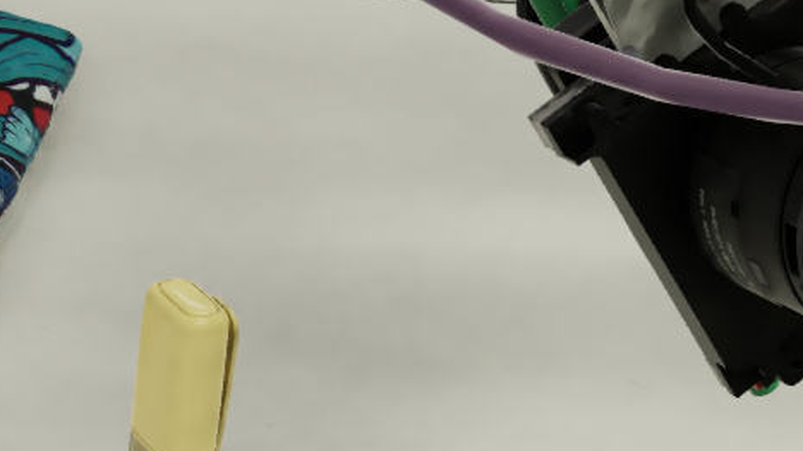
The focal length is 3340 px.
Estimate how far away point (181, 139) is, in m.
1.126
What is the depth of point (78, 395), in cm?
97.3
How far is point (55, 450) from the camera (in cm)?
94.5
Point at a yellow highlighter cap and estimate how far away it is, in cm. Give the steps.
Location: (177, 372)
Endpoints: (137, 365), (233, 378)
Size in pixels = sqrt((233 - 137)**2 + (378 - 365)**2) = 97 px
Actual size ~ 2.3 cm
Distance from the camera = focal length * actual size / size in pixels = 3340 * 2.3 / 97 = 79.2 cm
